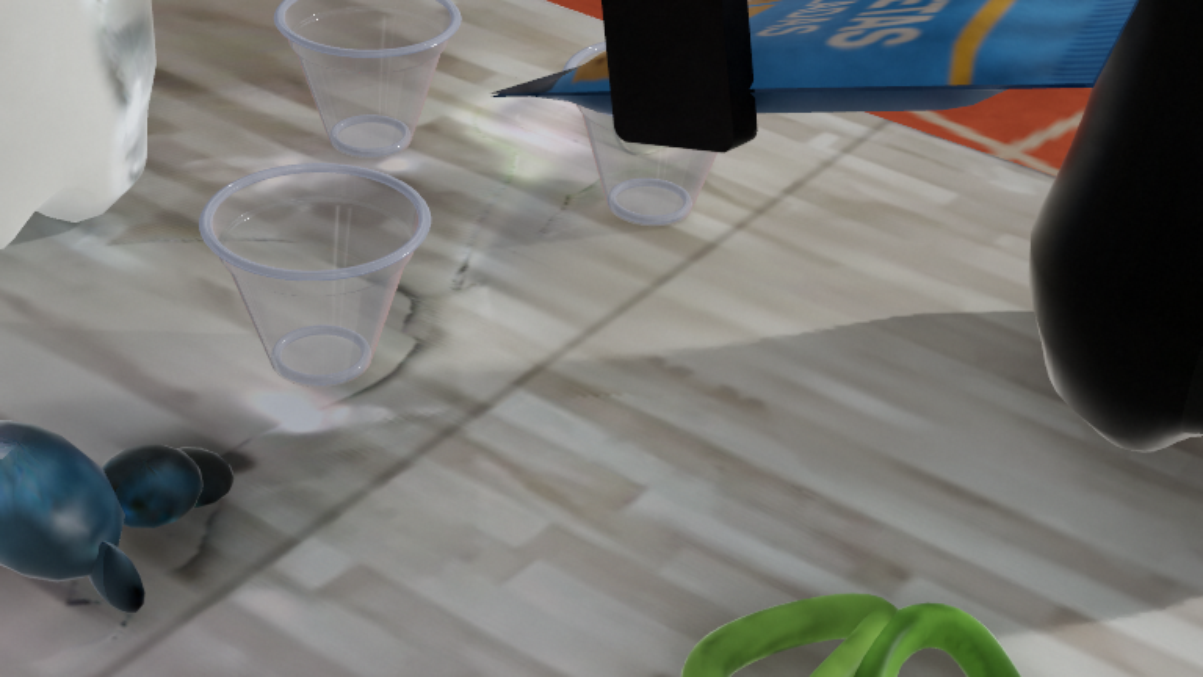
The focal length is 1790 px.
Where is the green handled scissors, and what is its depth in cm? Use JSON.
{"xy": [790, 627], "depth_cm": 35.4}
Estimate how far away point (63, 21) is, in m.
0.427
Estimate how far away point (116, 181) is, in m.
0.468
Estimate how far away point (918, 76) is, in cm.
24.6
